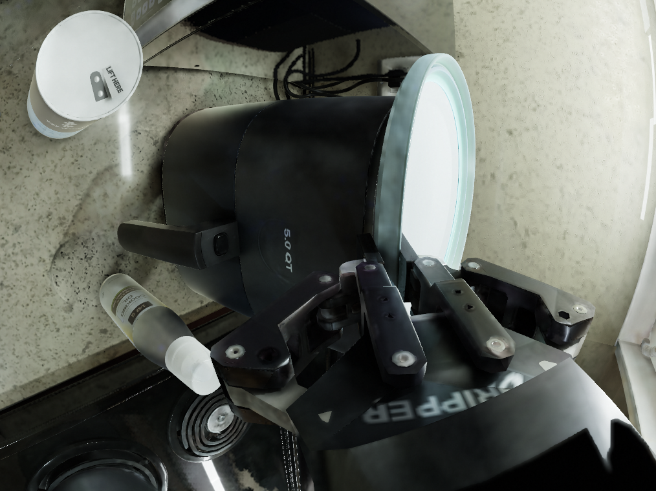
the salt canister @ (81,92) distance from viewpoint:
0.160m
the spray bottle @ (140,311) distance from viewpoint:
0.256m
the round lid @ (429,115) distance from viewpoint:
0.211m
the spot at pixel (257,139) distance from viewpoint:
0.258m
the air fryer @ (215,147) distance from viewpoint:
0.286m
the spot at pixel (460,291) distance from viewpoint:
0.098m
